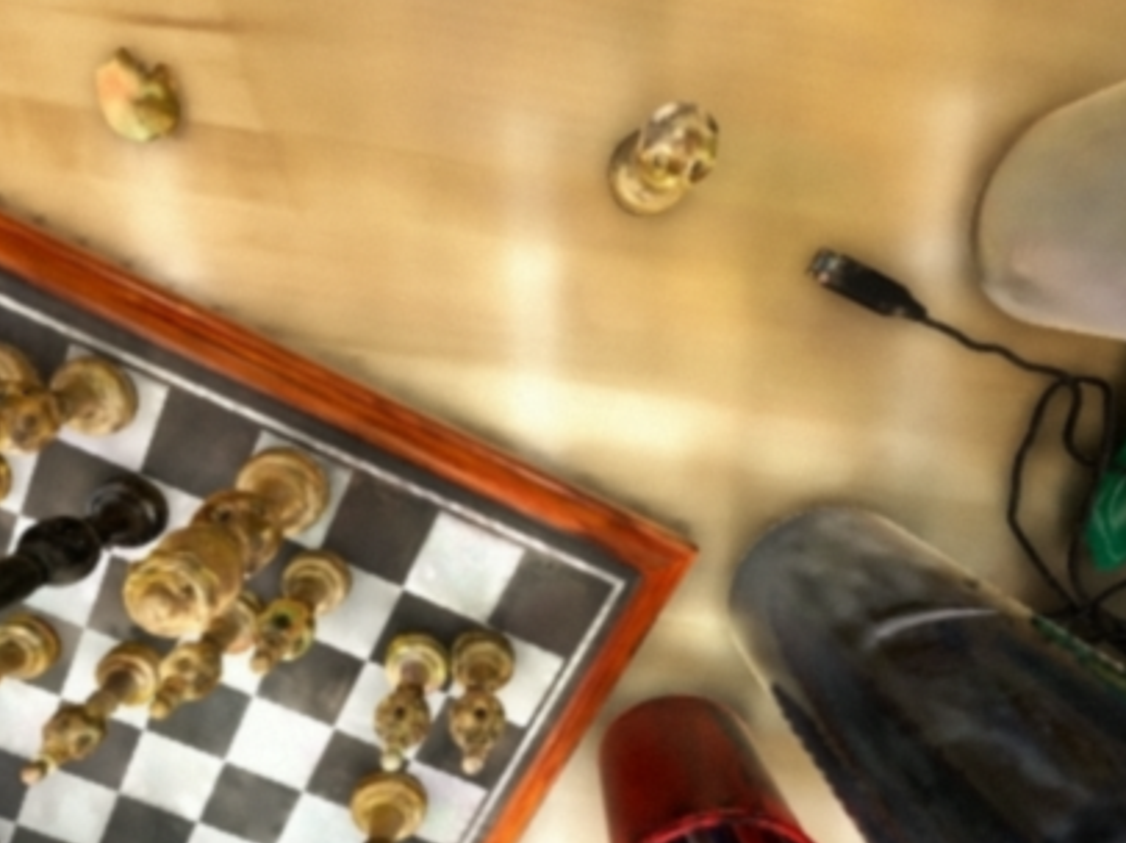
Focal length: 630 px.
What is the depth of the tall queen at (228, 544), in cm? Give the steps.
Physical span ≈ 2.7 cm
Edge pixels: (197, 512), (256, 573)
Span in the image = √((256 − 197)² + (573 − 512)²) = 85 px
Depth = focal length × physical span / span in the image = 630 × 2.7 / 85 = 20.0 cm
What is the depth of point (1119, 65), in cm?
23.7
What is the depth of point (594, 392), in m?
0.271
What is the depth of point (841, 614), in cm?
21.4
